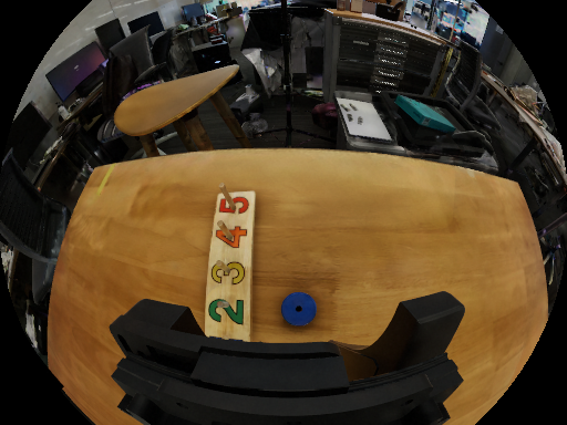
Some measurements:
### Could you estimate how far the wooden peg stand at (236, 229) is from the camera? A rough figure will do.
Estimated at 0.24m.

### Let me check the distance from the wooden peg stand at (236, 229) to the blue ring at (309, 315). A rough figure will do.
roughly 0.13m

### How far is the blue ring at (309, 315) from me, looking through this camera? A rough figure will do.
It's 0.19m away.

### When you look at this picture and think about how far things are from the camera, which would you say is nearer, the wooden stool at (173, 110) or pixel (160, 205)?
That's pixel (160, 205).

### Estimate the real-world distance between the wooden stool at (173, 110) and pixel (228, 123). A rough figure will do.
Around 0.26m.

